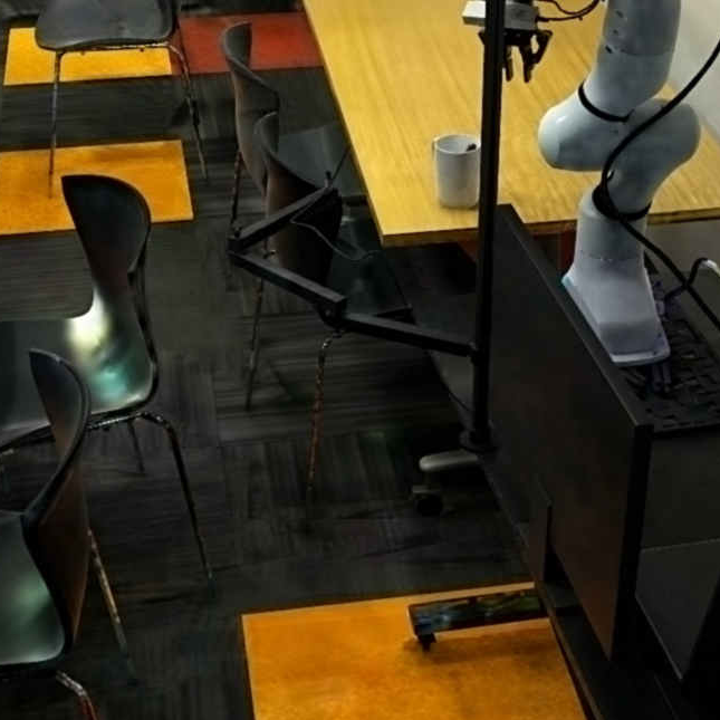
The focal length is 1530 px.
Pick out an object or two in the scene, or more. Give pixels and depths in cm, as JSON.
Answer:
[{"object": "chair", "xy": [34, 546], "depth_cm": 217.6}]

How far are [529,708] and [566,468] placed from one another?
113.7 cm

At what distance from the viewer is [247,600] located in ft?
10.416

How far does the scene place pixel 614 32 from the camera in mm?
2213

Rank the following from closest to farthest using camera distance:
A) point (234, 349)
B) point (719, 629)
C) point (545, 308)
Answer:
point (719, 629) → point (545, 308) → point (234, 349)

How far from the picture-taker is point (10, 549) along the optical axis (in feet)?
8.583

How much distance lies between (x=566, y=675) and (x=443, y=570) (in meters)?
0.395

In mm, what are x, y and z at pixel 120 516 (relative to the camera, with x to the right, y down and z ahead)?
(-537, 350, 3423)

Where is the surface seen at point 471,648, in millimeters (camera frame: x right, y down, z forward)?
(223, 575, 3040)

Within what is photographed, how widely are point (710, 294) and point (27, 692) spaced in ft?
4.913

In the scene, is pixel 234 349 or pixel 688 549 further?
pixel 234 349

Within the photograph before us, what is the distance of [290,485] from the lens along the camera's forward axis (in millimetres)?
3515

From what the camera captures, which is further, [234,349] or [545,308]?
[234,349]

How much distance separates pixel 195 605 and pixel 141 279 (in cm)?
75.6

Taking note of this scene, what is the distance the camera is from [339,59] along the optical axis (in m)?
3.645

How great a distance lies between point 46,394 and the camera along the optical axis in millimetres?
2539

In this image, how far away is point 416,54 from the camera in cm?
366.7

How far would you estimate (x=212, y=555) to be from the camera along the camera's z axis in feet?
10.831
